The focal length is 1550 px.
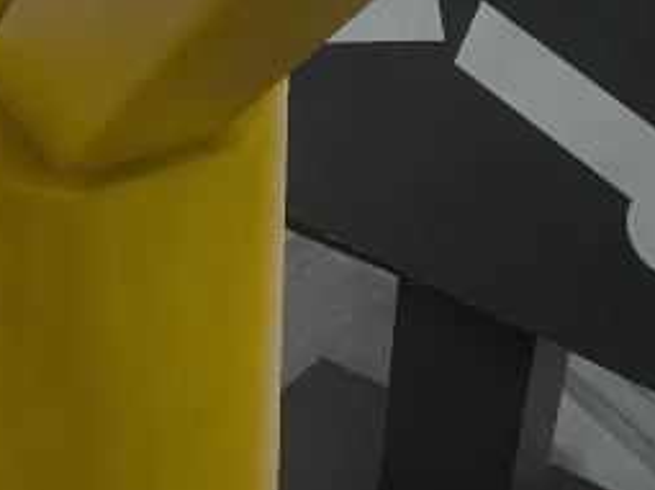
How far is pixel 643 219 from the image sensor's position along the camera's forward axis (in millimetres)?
234

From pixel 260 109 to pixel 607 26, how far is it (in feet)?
0.61

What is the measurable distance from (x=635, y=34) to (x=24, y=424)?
0.614 feet

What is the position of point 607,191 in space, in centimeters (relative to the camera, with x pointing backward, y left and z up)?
(-23.7, -4.2, 0.8)

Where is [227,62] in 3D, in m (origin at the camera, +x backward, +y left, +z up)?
(-0.036, 0.002, 0.004)

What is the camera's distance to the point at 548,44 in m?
0.23

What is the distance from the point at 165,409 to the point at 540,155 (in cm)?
19.9

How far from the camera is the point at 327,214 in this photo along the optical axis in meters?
0.28

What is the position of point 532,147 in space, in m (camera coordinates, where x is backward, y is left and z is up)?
(-0.242, -0.031, 0.015)

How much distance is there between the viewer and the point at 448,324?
0.982ft

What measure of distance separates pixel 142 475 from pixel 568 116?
19.4 cm

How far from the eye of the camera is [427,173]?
0.26 meters

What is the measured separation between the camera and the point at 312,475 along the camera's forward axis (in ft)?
1.20

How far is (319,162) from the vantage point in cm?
27.4

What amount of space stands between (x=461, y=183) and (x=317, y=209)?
0.110 feet

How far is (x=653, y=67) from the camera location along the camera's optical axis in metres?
0.22

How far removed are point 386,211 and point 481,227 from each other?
0.02 meters

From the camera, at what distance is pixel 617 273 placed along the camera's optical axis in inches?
9.49
